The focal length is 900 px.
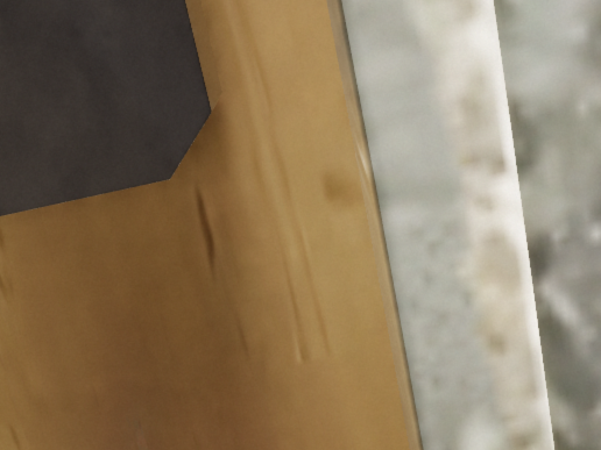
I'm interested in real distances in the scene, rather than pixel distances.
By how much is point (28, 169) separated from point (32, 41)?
0.450ft

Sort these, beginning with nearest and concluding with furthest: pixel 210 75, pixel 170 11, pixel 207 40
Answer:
1. pixel 170 11
2. pixel 210 75
3. pixel 207 40

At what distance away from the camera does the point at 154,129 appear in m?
0.970

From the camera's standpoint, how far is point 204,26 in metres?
1.114

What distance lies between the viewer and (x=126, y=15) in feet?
3.086

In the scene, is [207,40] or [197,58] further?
[207,40]

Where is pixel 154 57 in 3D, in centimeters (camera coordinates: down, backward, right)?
(-17.7, -95.2, -15.5)

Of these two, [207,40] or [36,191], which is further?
[207,40]

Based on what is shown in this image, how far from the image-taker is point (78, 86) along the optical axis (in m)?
0.957

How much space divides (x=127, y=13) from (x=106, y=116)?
11.1cm

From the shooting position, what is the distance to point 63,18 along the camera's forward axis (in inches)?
36.98

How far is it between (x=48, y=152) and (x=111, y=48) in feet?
0.438

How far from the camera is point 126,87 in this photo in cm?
95.9

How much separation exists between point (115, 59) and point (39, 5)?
0.095 metres

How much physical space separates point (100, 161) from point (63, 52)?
4.73 inches

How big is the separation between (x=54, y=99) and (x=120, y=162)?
0.096m

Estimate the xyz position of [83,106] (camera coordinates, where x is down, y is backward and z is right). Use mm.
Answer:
(-127, -962, -233)

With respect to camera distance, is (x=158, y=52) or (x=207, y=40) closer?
(x=158, y=52)

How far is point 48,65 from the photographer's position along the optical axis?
95.1 centimetres

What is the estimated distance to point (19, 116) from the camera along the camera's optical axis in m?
0.963

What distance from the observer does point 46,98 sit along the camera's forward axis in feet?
3.146

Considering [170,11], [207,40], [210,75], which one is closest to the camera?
[170,11]

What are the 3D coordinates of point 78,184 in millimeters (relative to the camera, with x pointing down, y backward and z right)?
(-45, -982, -243)
